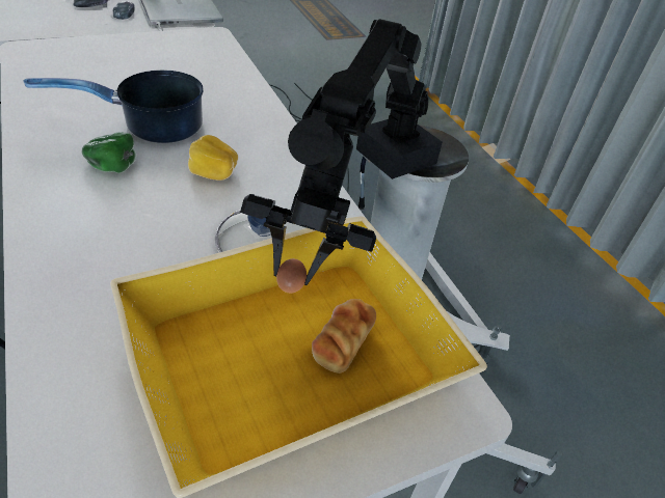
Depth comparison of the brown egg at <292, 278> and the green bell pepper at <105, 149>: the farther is the green bell pepper.
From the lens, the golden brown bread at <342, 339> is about 73 centimetres away.
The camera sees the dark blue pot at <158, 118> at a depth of 108 centimetres.
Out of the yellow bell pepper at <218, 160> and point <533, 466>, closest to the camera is the yellow bell pepper at <218, 160>.
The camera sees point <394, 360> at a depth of 76 centimetres.
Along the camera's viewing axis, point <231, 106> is 127 centimetres out.
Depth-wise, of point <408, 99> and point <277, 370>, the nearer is point <277, 370>.
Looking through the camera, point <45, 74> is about 130 centimetres away.
